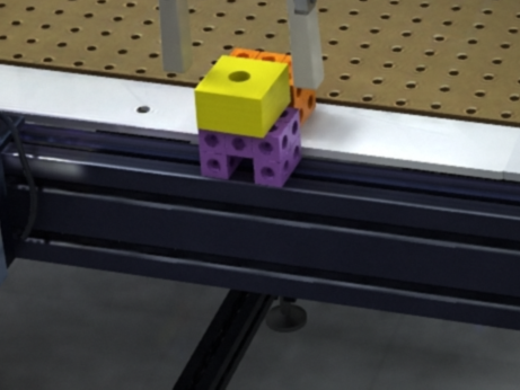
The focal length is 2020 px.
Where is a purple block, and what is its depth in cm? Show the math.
Location: (225, 152)
Edge pixels: (199, 153), (301, 145)
Apparent span = √((301 − 199)² + (153 − 145)²) = 102 px
True span ≈ 7.1 cm
Distance = focal length × true span / apparent span = 2020 × 7.1 / 102 = 140.6 cm
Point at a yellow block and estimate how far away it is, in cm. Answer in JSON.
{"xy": [237, 89], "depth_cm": 135.6}
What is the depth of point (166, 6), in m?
1.354
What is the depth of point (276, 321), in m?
2.914
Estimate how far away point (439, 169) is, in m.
1.386
